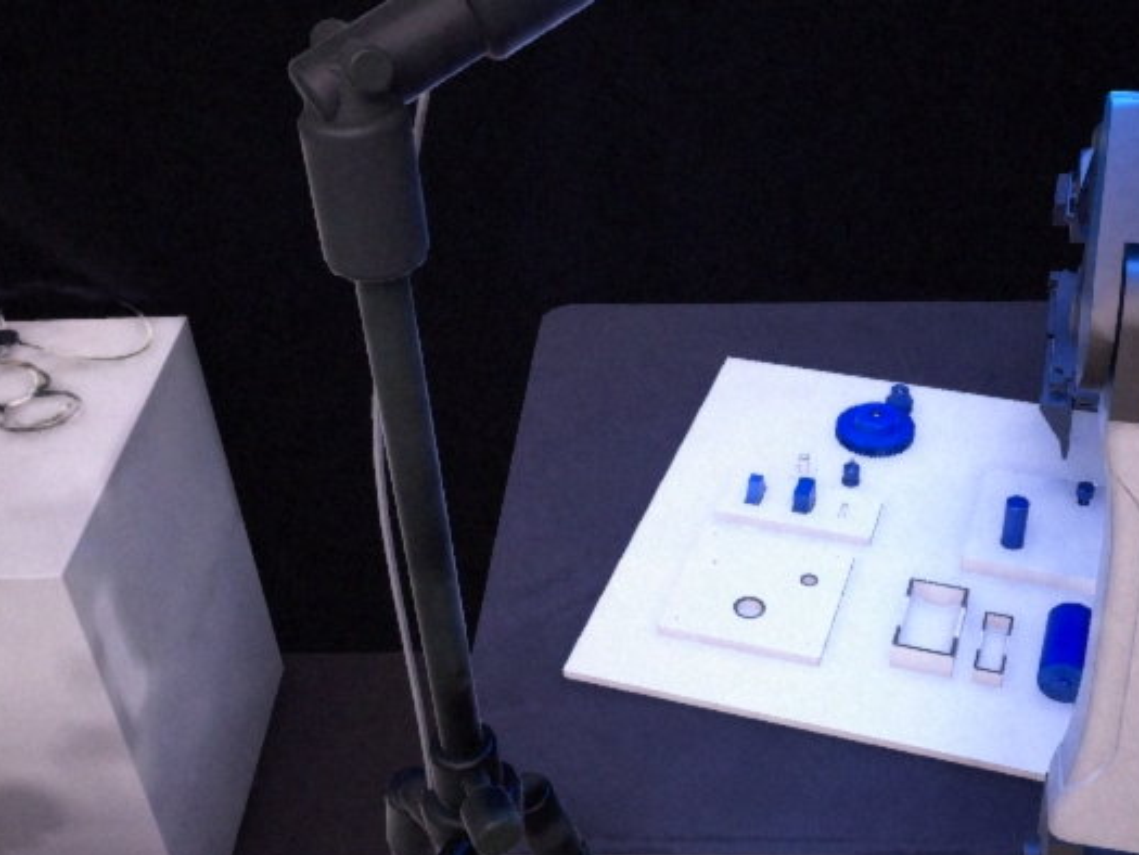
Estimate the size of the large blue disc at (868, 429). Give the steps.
True size ≈ 6.1 cm
Edge pixels: (835, 429), (914, 429)
Size in pixels = 914 - 835 = 79 px
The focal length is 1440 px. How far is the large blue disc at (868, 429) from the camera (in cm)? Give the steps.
Distance = focal length × true size / size in pixels = 1440 × 6.1 / 79 = 111.2 cm
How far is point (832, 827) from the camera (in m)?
0.84
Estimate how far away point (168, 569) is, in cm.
156.3
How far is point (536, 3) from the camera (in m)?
0.49
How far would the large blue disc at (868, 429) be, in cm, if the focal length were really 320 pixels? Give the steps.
Distance = focal length × true size / size in pixels = 320 × 6.1 / 79 = 24.7 cm
